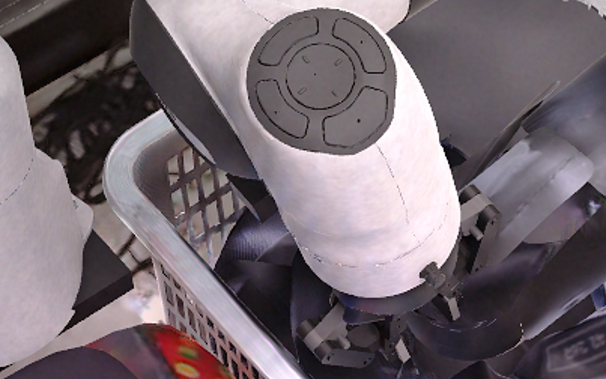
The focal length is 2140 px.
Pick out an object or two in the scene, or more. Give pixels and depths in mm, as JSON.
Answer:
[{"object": "white perforated basket", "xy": [154, 223], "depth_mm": 1434}]

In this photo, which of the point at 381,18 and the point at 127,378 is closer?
the point at 381,18

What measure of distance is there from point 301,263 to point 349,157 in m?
0.458

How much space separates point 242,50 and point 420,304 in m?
0.225

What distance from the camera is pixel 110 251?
4.810 feet

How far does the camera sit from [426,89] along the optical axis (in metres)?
1.445

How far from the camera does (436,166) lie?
3.409 feet

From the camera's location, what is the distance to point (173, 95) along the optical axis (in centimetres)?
104.0

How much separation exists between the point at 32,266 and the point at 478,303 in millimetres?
294

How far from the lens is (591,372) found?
1332 millimetres

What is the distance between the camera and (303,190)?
995mm

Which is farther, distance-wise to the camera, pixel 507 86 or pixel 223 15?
pixel 507 86

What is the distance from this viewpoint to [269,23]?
991mm

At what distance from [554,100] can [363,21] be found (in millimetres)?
363

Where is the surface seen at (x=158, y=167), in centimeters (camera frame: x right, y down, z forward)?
(-10.1, -1.5, 150.3)

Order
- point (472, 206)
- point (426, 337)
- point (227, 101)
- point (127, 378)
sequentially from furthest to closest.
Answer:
point (127, 378)
point (426, 337)
point (472, 206)
point (227, 101)

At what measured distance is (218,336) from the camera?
4.866ft

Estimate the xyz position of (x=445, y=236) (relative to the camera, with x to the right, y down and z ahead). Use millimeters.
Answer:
(73, 24, 1096)
